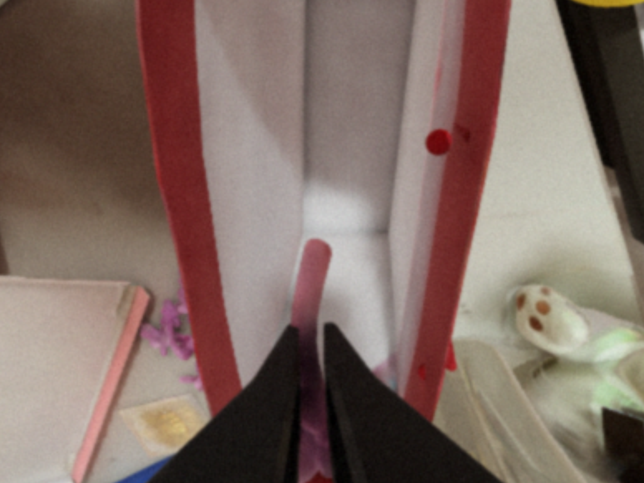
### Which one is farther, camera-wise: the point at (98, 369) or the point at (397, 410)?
point at (98, 369)

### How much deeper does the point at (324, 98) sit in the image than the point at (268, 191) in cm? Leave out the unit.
7.9

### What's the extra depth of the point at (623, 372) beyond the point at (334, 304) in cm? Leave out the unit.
6.0

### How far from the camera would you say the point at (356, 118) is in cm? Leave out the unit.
31.0

